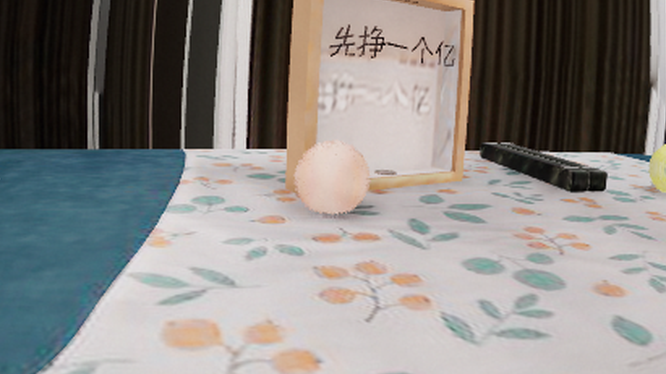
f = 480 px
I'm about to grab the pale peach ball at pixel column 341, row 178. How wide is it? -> Probably around 0.063 m.
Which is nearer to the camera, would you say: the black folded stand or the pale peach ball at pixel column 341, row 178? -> That would be the pale peach ball.
